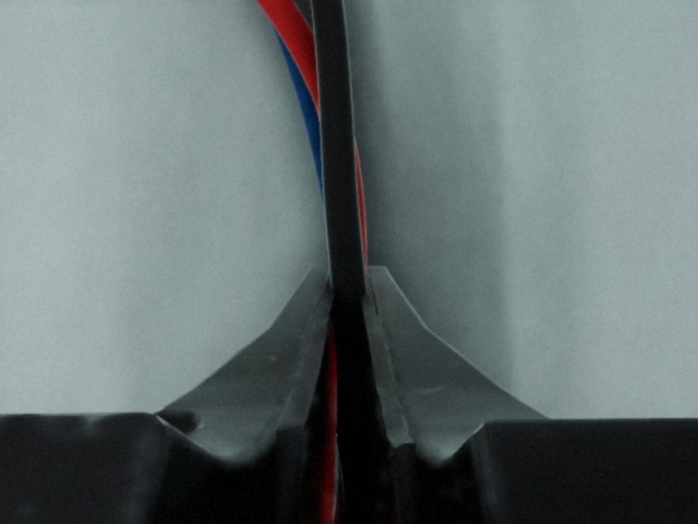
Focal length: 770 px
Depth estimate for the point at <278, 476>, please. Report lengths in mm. That's 72 mm.
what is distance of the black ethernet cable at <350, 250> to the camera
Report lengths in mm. Approximately 128 mm.
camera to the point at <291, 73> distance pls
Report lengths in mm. About 154 mm.
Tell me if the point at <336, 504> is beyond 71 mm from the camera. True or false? true
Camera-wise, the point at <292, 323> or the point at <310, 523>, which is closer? The nearer one is the point at <310, 523>.
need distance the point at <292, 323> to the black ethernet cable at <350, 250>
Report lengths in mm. It comes to 21 mm.
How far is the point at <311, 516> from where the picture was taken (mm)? About 84 mm from the camera.
